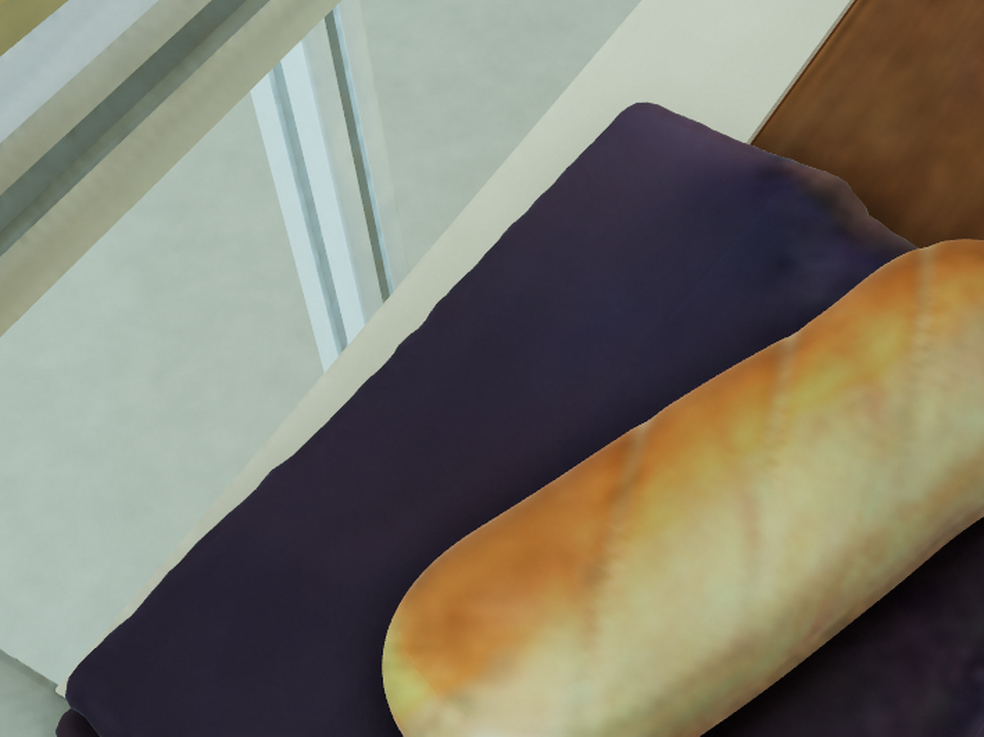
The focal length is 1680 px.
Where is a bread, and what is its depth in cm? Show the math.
Pixel: (732, 485)
Opposite edges: (667, 405), (822, 645)
Apparent size = sqrt((822 - 667)**2 + (645 - 405)**2) = 286 px
Real size ~ 3.2 cm
Depth = focal length * real size / apparent size = 1680 * 3.2 / 286 = 18.8 cm
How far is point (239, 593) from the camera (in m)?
0.209
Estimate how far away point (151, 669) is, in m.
0.204
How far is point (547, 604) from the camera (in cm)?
17.5
